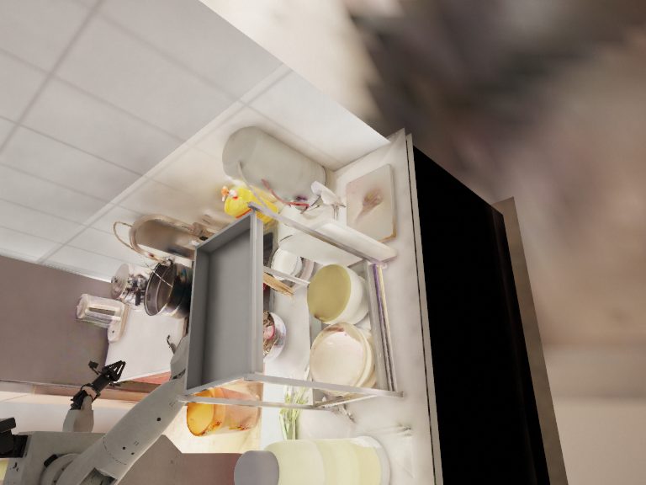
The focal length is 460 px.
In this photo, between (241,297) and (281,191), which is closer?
(241,297)

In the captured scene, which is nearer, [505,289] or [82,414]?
[505,289]

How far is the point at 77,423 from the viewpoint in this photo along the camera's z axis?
75.86 inches

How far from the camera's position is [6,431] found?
1.337 metres

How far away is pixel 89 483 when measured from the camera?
1244mm

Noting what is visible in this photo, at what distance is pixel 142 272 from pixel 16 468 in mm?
1044

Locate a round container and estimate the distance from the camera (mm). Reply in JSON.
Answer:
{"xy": [344, 295], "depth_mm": 1243}

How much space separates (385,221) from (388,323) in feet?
1.074

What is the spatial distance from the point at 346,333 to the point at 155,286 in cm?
132.1

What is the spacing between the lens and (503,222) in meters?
2.017

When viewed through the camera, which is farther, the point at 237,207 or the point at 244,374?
the point at 237,207

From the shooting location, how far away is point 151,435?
1.260 meters

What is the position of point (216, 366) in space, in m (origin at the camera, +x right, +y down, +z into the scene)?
(-0.241, 0.281, 1.042)

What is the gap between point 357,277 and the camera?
1.293m

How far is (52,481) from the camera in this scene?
129.4cm

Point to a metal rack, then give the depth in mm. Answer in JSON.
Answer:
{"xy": [232, 311], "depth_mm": 1065}

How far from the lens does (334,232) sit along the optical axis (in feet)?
4.072

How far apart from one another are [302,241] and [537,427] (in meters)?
1.133

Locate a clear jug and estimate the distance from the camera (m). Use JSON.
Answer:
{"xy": [112, 312], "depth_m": 2.575}

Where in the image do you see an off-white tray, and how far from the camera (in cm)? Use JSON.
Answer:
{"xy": [371, 215], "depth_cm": 148.5}

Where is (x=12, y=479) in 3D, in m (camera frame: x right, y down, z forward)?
(-0.908, 0.692, 1.344)
